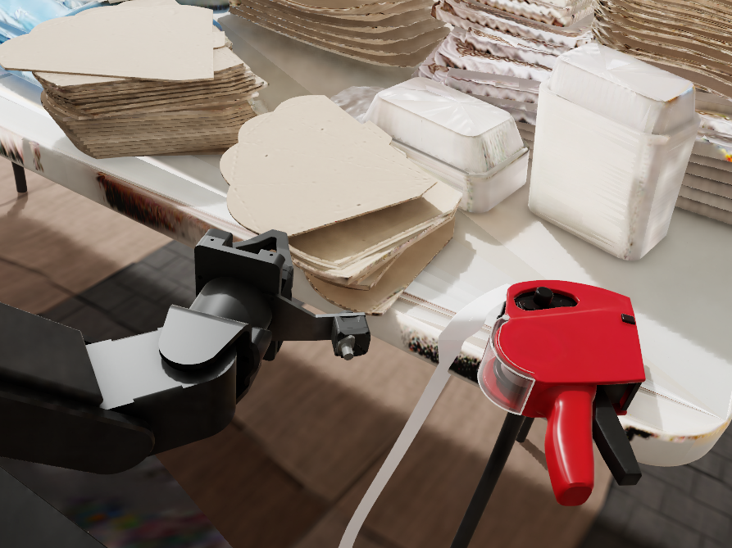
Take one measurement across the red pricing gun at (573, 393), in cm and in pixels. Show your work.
True size ≈ 13.1 cm
Opposite edges: (481, 389), (634, 396)
Size in the image = sqrt((634 - 481)^2 + (396 - 389)^2) = 153 px
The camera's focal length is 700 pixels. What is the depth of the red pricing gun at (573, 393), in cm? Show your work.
Depth = focal length * true size / size in the image = 700 * 13.1 / 153 = 59.9 cm
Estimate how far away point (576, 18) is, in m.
0.898
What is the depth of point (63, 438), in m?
0.393
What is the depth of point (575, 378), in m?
0.570
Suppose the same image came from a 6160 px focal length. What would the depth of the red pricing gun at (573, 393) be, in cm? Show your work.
Depth = focal length * true size / size in the image = 6160 * 13.1 / 153 = 527.4 cm
